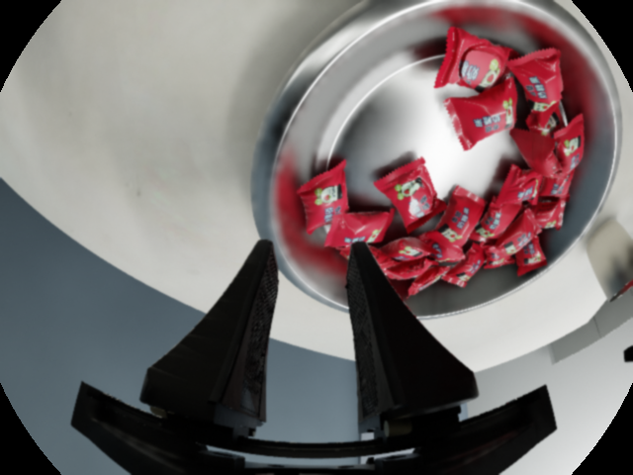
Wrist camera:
(1) Taking depth into account, what's the distance between the spot at (498, 287) and the red candy @ (332, 198)?
Solution: About 6.7 inches, straight-line.
(2) Compute the norm of the vector from the spot at (335, 210) to the spot at (466, 123).
Solution: They're about 3.2 inches apart.
(3) Tell me whether the spot at (466, 123) is closer to the camera than the spot at (547, 233). Yes or no?
Solution: yes
(4) Estimate the distance that separates the spot at (446, 185) and the spot at (131, 368).
Solution: ~25.0 inches
